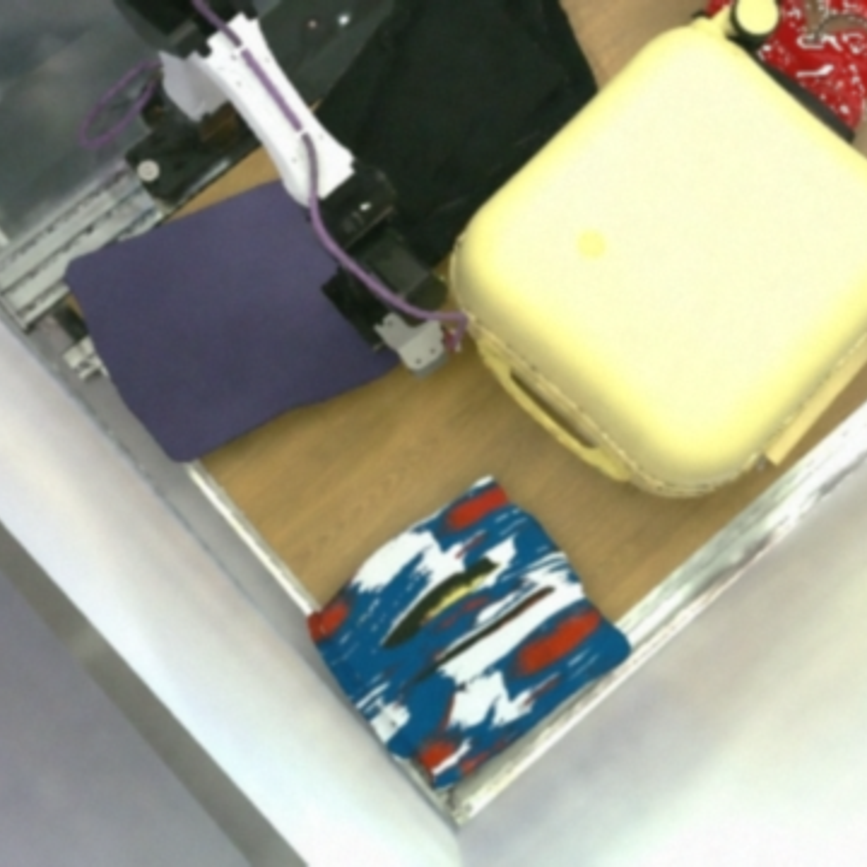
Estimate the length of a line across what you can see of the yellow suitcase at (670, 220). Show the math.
Actual size ≈ 42.0 cm
Edge pixels: (562, 127), (852, 376)
Apparent size = √((852 - 562)² + (376 - 127)²) = 382 px
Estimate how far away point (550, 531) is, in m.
1.52
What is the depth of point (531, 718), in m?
1.45
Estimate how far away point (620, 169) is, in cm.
135.3
